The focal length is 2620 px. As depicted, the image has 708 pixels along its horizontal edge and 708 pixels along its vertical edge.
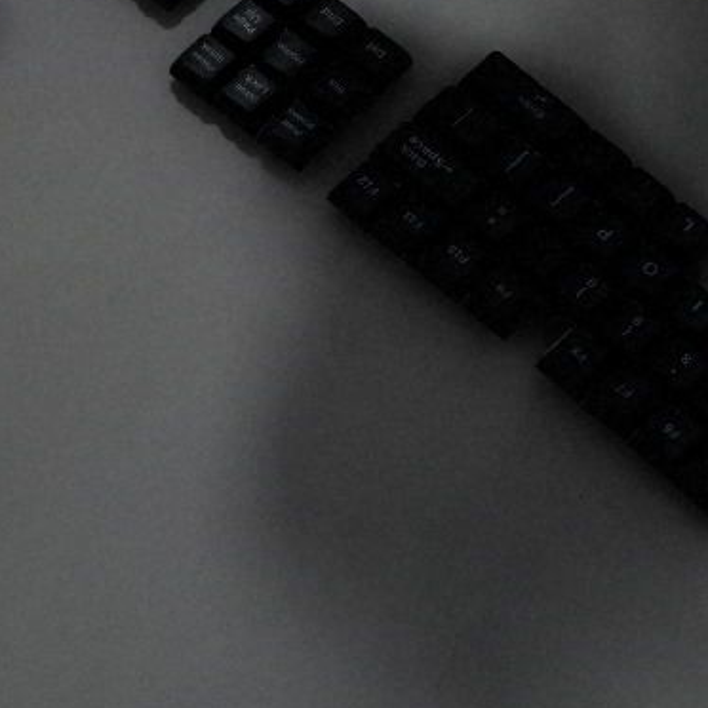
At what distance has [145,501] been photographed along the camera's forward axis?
0.76 metres

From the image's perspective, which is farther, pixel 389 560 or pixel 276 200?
pixel 276 200

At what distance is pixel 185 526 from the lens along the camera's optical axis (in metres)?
0.75

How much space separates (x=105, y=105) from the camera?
2.692 ft

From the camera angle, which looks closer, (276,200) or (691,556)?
(691,556)

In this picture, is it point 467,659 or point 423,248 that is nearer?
point 467,659

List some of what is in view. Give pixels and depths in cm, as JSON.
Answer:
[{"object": "del keycap", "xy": [381, 63], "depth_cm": 81.6}]

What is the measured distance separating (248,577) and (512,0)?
0.22 meters

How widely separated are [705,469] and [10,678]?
0.20 meters

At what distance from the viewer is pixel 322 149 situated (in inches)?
31.88

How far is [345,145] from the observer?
0.81 meters

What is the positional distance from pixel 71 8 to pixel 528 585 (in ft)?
0.80

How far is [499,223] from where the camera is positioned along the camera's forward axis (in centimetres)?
78.9

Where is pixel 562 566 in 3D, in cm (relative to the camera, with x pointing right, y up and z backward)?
(5.9, -6.1, -75.0)

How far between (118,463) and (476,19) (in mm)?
191

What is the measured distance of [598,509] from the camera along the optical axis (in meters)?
0.76

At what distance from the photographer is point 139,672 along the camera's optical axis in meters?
0.73

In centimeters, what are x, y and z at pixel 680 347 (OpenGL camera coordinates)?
(9.6, 0.2, -77.1)
